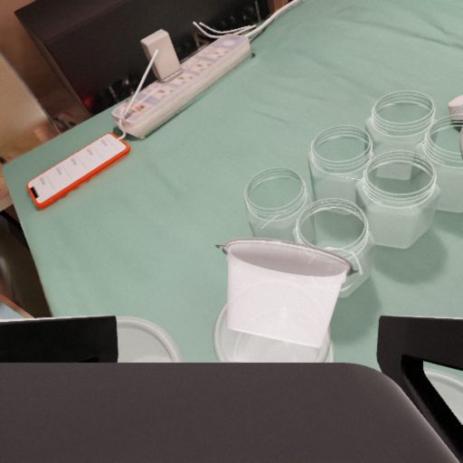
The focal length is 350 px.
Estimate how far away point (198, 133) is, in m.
0.503
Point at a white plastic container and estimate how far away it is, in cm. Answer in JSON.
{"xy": [290, 293], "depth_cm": 16.4}
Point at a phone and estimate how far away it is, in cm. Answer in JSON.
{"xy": [47, 181], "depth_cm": 51.3}
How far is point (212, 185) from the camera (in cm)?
42.9
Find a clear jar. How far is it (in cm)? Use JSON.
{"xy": [393, 186], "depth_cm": 33.3}
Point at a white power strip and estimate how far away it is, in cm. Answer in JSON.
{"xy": [149, 115], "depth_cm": 52.0}
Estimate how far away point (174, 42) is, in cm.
65.2
